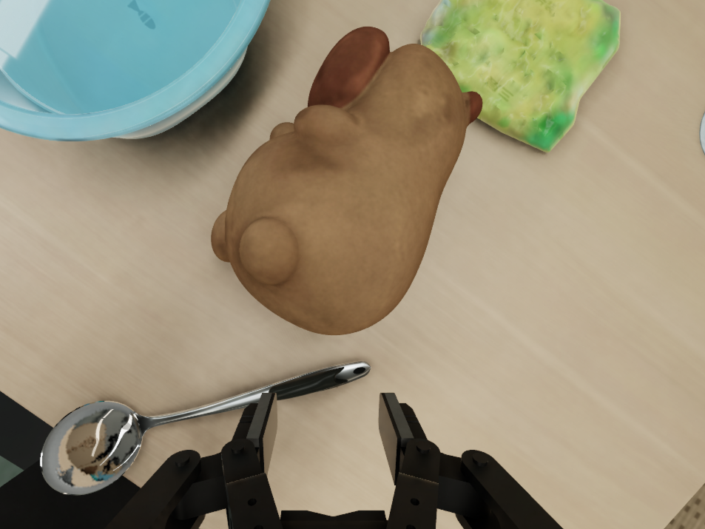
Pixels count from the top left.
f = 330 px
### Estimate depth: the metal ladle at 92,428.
267 millimeters.

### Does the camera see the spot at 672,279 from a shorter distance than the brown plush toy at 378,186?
No.

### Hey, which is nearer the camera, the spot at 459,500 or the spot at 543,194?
The spot at 459,500.

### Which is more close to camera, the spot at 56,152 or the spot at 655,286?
The spot at 56,152.

